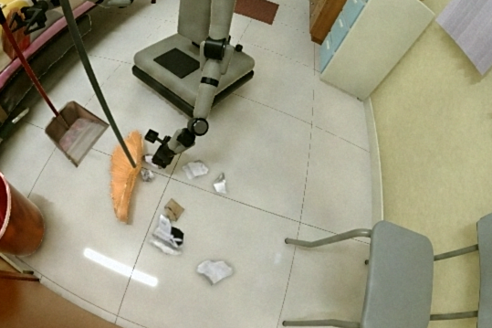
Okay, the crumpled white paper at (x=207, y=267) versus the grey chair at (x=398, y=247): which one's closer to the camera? The grey chair, I think.
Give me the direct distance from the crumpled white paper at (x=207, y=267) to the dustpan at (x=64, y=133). They're about 91.8 centimetres apart.
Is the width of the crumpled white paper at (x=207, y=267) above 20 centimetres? no
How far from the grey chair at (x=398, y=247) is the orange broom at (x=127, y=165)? About 103.4 centimetres, straight-line.
